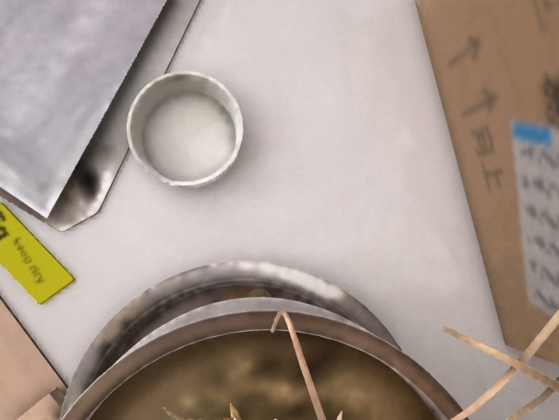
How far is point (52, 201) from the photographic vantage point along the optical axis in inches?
16.20

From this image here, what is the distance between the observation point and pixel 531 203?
367mm

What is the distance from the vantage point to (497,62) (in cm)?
36.6

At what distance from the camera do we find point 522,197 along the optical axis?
37.7 cm

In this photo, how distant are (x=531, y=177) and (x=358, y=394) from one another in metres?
0.19

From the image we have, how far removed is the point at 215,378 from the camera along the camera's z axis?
256mm

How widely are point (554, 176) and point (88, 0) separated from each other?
0.36m

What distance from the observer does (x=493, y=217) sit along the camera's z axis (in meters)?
0.42

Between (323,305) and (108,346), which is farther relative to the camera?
(323,305)

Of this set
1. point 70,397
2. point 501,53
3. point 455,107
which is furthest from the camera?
point 455,107

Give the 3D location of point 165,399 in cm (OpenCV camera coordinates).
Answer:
(-5.4, 8.9, 25.4)

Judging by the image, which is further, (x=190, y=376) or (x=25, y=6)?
(x=25, y=6)

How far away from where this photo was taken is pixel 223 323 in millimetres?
243

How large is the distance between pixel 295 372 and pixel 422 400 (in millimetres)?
69

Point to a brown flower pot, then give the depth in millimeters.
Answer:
(274, 381), 257 millimeters

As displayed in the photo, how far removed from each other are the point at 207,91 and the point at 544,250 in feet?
0.89

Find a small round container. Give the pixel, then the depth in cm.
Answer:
(192,108), 44.4 cm

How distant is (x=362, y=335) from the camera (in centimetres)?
24.8

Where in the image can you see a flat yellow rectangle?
(26, 256)

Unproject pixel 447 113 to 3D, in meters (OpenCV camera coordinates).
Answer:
(0.139, -0.080, 0.458)
